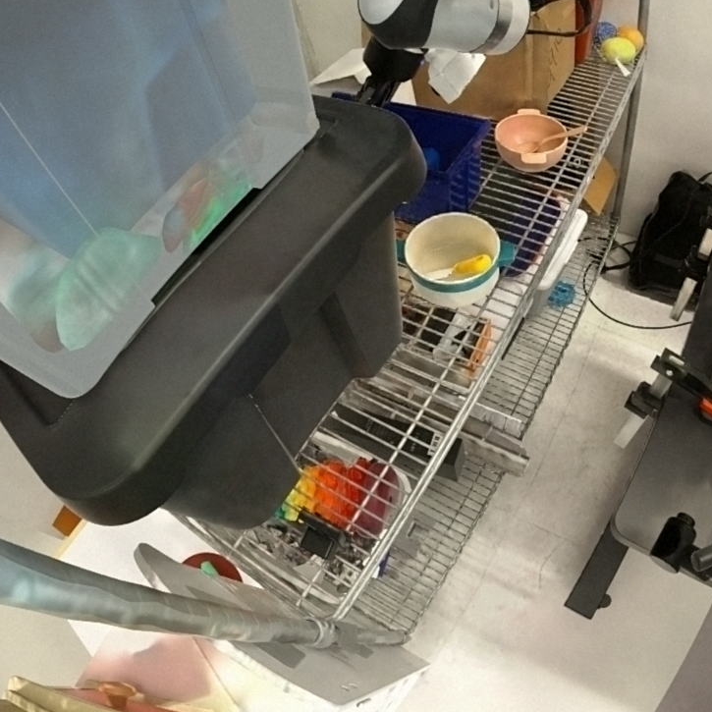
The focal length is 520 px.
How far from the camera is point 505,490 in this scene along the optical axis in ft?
4.059

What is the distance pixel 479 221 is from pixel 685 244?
92.3 centimetres

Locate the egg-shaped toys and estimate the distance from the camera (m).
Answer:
[604,43], 0.880 m

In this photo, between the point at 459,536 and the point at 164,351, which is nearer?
the point at 164,351

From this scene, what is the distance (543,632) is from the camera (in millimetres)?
1031

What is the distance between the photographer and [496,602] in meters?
1.098

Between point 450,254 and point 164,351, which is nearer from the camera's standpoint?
point 164,351

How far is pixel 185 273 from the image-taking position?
1.246ft

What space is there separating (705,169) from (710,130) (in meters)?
0.136

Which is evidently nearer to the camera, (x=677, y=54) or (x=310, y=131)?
(x=310, y=131)

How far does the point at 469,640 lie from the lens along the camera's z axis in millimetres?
1065

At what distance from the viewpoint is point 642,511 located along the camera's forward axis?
44.4 cm

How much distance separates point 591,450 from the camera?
1.231 m

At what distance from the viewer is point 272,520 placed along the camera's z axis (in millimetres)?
1068

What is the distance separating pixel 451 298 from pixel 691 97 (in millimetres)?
1028

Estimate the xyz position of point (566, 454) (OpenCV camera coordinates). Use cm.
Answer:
(54.3, 25.4, 124.4)

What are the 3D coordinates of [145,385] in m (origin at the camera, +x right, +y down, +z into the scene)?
(-0.145, 0.020, 0.337)

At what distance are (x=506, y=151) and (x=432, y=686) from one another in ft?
3.710
